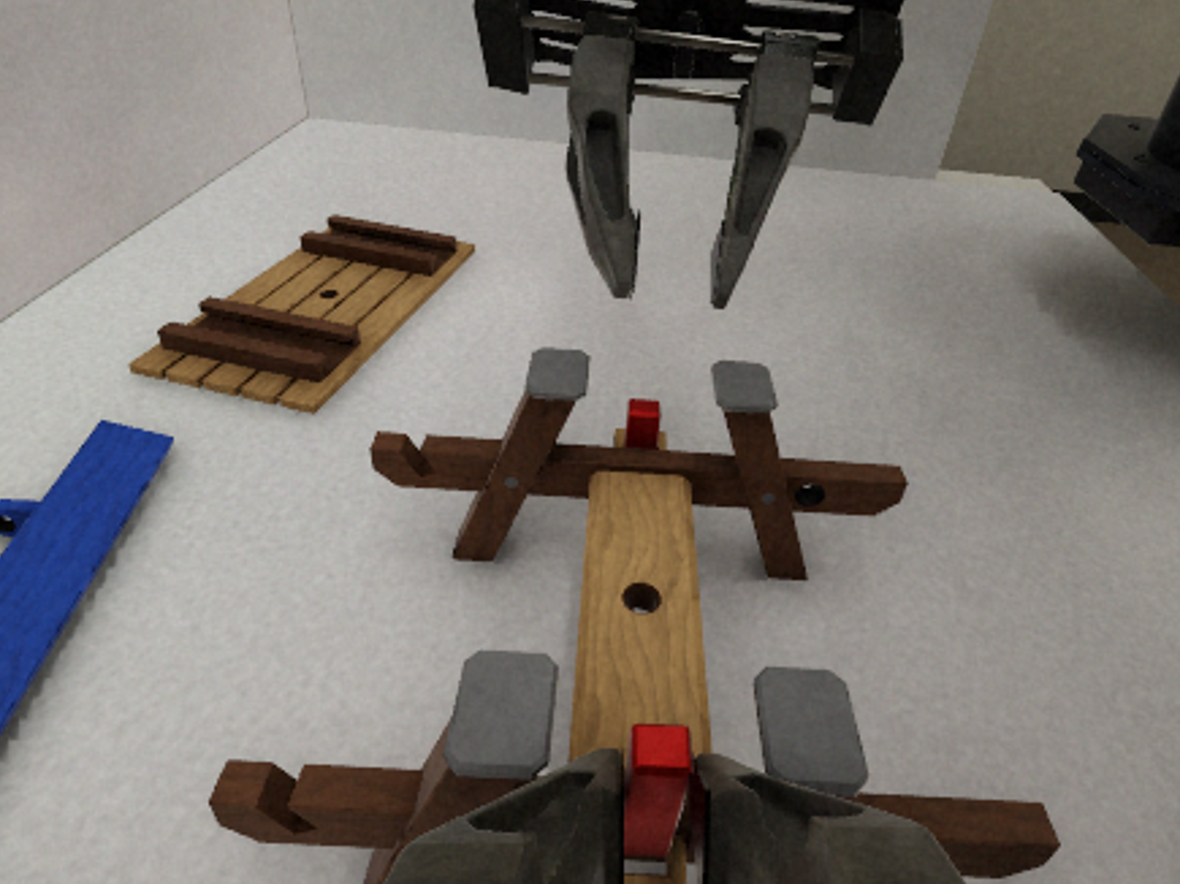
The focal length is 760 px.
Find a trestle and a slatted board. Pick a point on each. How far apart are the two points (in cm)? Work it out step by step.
Trestle: pixel (511, 459), depth: about 26.3 cm
Slatted board: pixel (305, 296), depth: about 43.6 cm
Offset across the image: about 16.4 cm
Depth offset = 43.6 - 26.3 = 17.3 cm
Total distance = sqrt(offset across the image^2 + depth offset^2) = sqrt(16.4^2 + 17.3^2) = 23.8 cm
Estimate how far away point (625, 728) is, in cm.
19.1
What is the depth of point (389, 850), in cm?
18.1
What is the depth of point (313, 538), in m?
0.297
